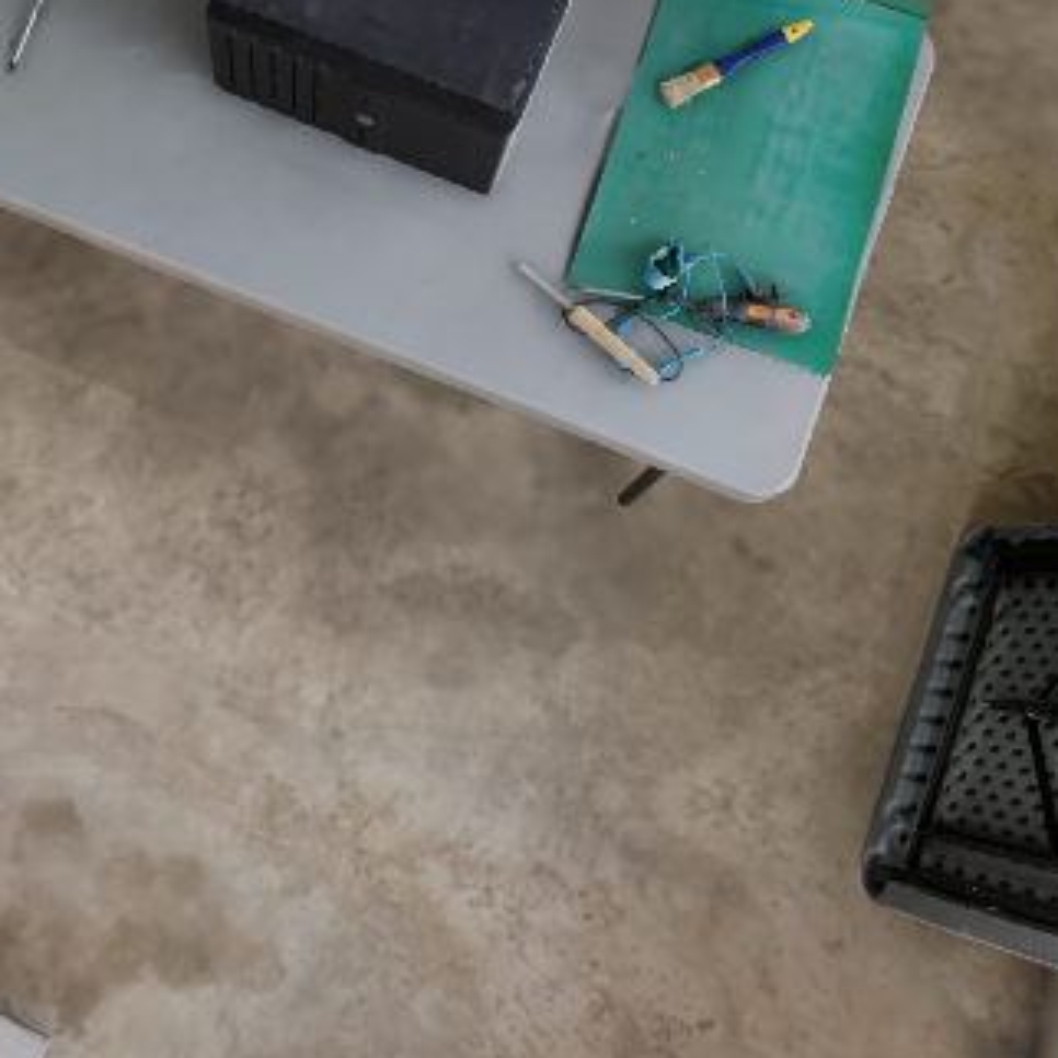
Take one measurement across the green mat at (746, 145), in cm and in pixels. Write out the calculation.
Physical span ≈ 30.6 cm
Edge pixels: (624, 105), (883, 190)
Apparent span = √((883 - 624)² + (190 - 105)²) = 273 px
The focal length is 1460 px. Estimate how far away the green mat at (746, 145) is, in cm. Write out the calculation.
Depth = focal length × physical span / apparent span = 1460 × 30.6 / 273 = 163.6 cm
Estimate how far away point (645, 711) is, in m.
2.209
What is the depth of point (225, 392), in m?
2.315
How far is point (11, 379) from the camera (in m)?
2.313
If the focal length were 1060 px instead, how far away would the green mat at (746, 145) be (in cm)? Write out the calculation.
Depth = focal length × physical span / apparent span = 1060 × 30.6 / 273 = 118.8 cm
